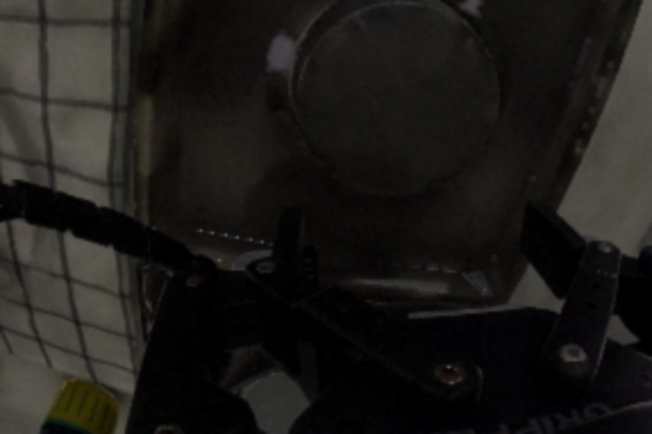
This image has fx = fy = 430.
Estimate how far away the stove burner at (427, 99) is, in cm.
18.3
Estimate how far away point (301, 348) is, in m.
0.095
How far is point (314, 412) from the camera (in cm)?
7.0
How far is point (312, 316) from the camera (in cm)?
8.7
